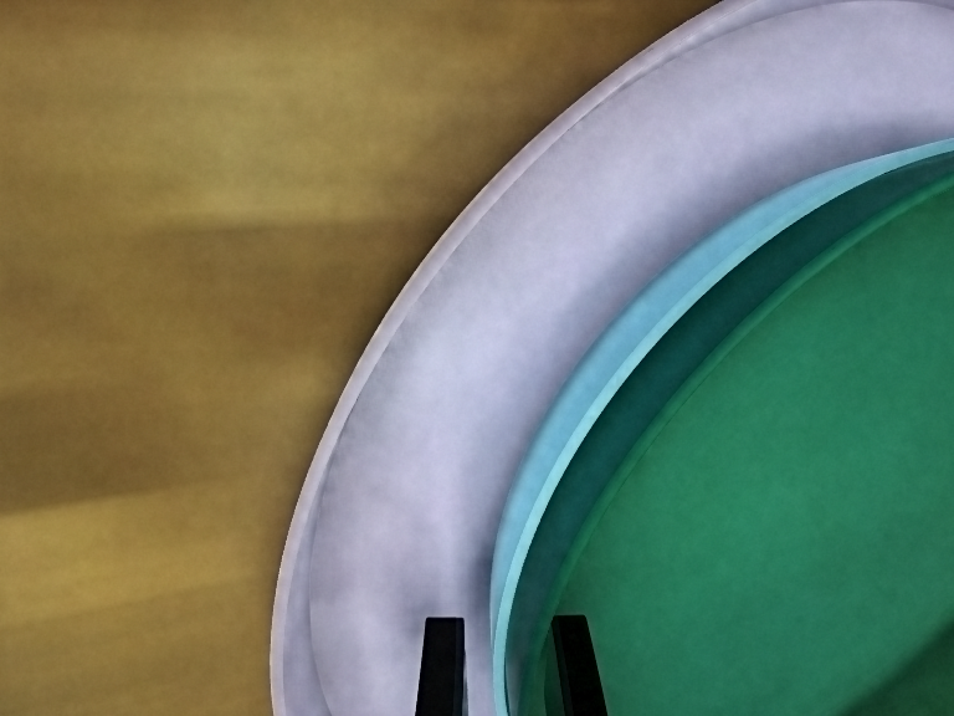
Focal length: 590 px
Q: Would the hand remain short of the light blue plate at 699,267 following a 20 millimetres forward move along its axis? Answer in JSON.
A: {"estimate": false}
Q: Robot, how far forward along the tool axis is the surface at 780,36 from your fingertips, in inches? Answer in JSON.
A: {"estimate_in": 1.1}
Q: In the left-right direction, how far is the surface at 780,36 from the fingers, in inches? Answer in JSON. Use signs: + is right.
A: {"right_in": 1.8}
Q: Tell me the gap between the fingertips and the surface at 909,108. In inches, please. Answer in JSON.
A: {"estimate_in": 5.3}
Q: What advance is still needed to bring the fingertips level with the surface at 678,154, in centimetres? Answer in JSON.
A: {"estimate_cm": 2.3}
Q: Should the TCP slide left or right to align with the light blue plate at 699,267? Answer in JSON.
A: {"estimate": "right"}
